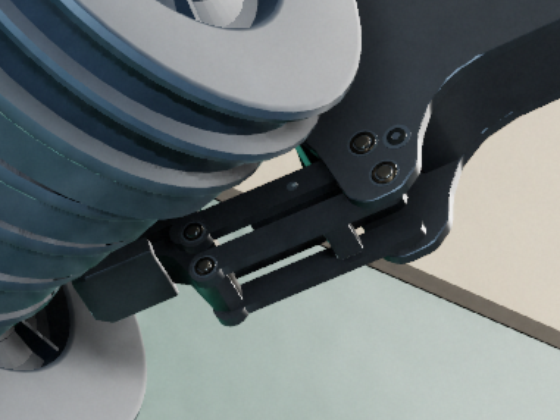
what depth is pixel (441, 115) at
In m, please. Leave out the unit. 1.30
Pixel (46, 2) to pixel (36, 196), how far (m)? Leave out the unit. 0.04
Depth reading at pixel (491, 81) (m)? Leave out the unit. 1.30
Work out how far pixel (438, 96) is from the camera's viewpoint. In m, please. Leave out the unit. 1.29
Q: distance between pixel (438, 96) and pixel (357, 128) (m)? Leave out the unit. 0.02
distance pixel (5, 140) and pixel (491, 81)
In m, please. Leave out the unit. 0.13
